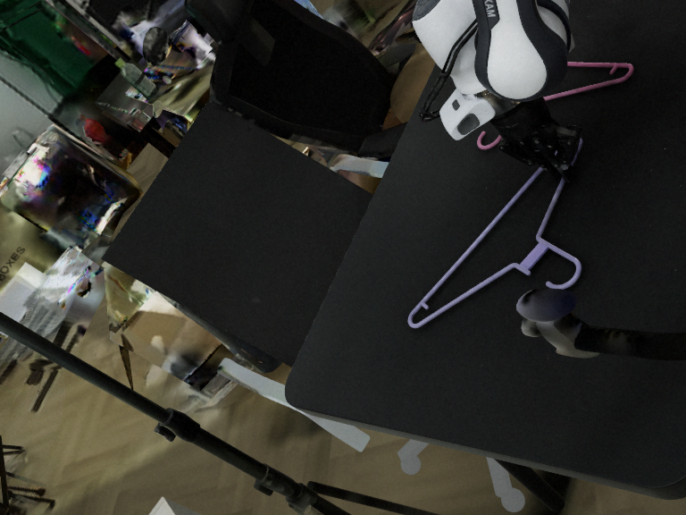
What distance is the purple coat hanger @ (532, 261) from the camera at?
The depth is 0.999 m.
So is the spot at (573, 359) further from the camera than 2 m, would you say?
no
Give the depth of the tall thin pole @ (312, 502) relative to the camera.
About 1.099 m.
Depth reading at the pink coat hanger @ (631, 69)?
It's 1.098 m away.
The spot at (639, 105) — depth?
1.053 m.
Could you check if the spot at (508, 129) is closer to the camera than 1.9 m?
yes
